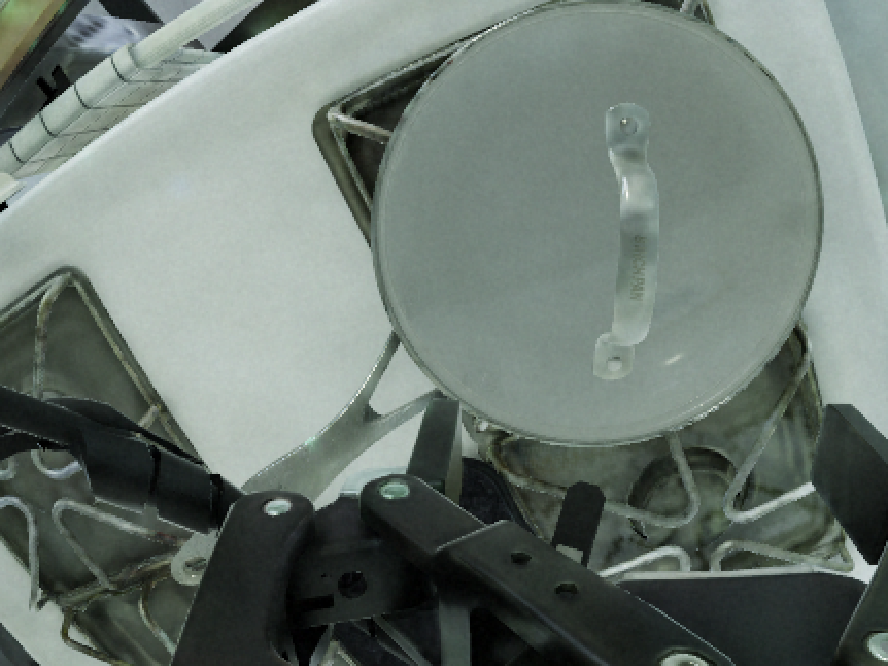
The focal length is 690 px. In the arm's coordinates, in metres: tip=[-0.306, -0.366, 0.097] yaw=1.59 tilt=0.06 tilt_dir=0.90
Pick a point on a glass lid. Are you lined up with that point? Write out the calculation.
Glass lid: pixel (672, 192)
Spot straight below the gripper: (561, 274)
Offset right in the picture ≈ 0.045 m
Offset up in the picture ≈ 0.036 m
Picture right, in the arm's axes = (cos(yaw), sin(yaw)) = (cos(1.59), sin(1.59)) = (-0.019, 1.000)
Picture up, in the arm's axes = (-sin(yaw), cos(yaw)) = (-1.000, -0.019)
Move = offset right × picture right + offset up × picture up = 0.045 × (-0.019, 1.000) + 0.036 × (-1.000, -0.019) = (-0.037, 0.044) m
New position = tip + move = (-0.306, -0.366) + (-0.037, 0.044) = (-0.343, -0.322) m
Length of the move = √((-0.037)² + 0.044²) = 0.057 m
Lined up (within 0.02 m)? 0.057 ≥ 0.02, so no
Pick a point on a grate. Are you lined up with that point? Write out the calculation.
Grate: pixel (806, 487)
Spot straight below the gripper: (561, 274)
Offset right in the picture ≈ 0.183 m
Offset up in the picture ≈ -0.161 m
Picture right, in the arm's axes = (cos(yaw), sin(yaw)) = (cos(1.59), sin(1.59)) = (-0.019, 1.000)
Picture up, in the arm's axes = (-sin(yaw), cos(yaw)) = (-1.000, -0.019)
Move = offset right × picture right + offset up × picture up = 0.183 × (-0.019, 1.000) + (-0.161) × (-1.000, -0.019) = (0.158, 0.186) m
New position = tip + move = (-0.306, -0.366) + (0.158, 0.186) = (-0.148, -0.180) m
Length of the move = √(0.158² + 0.186²) = 0.244 m
Lined up (within 0.02 m)? 0.244 ≥ 0.02, so no
